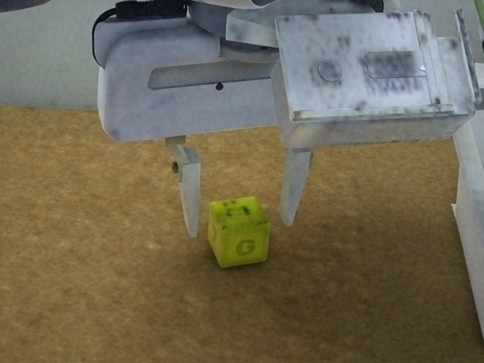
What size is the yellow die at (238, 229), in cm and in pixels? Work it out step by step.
Actual size ≈ 4.9 cm
Edges: (234, 199), (243, 264)
Size in pixels = √((243 - 234)² + (264 - 199)²) = 66 px
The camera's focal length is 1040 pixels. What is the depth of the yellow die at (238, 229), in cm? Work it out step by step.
Depth = focal length · actual size / size in pixels = 1040 · 4.9 / 66 = 77.2 cm
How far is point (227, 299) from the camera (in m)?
0.735
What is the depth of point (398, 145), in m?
0.912
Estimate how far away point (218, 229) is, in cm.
75.0
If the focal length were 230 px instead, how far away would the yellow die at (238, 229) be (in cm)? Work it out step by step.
Depth = focal length · actual size / size in pixels = 230 · 4.9 / 66 = 17.1 cm
